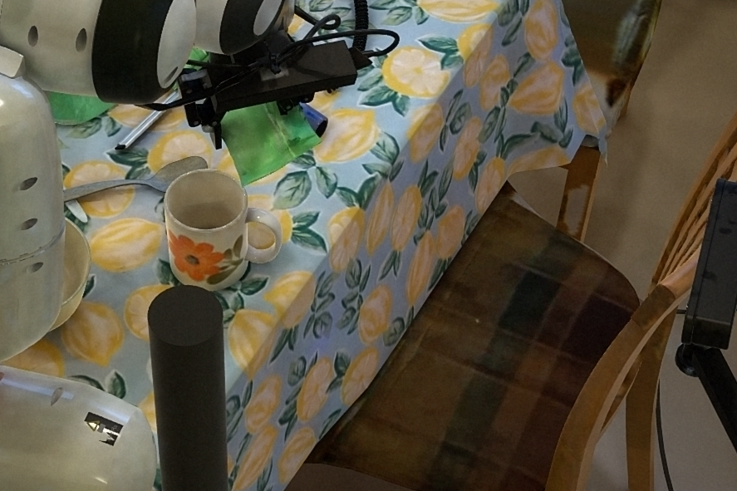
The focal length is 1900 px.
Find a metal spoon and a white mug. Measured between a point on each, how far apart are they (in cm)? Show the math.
Metal spoon: pixel (163, 174), depth: about 204.7 cm
White mug: pixel (198, 197), depth: about 195.8 cm
Difference in the image plane: about 5.3 cm
Depth difference = 204.7 - 195.8 = 8.9 cm
Straight-line distance = sqrt(difference in the image plane^2 + depth difference^2) = sqrt(5.3^2 + 8.9^2) = 10.4 cm
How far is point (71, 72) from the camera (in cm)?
122.5
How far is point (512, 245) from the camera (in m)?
2.384
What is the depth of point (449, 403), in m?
2.239
